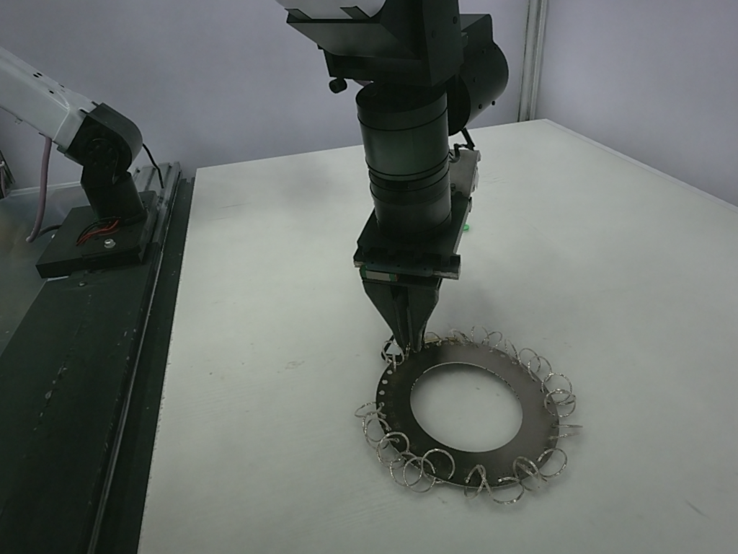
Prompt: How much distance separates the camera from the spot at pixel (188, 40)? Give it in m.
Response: ~0.895 meters

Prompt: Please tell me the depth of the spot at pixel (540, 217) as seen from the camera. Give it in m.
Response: ~0.670 meters

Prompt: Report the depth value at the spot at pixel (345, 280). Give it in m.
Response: ~0.569 meters

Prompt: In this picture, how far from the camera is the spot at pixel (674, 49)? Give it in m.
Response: ~0.713 meters

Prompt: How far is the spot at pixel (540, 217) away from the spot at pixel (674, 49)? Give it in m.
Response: ~0.323 meters

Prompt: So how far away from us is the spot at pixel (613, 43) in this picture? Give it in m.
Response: ~0.829 meters

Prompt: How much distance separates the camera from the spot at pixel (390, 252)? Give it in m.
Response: ~0.363 meters

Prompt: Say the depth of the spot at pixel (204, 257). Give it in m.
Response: ~0.638 meters

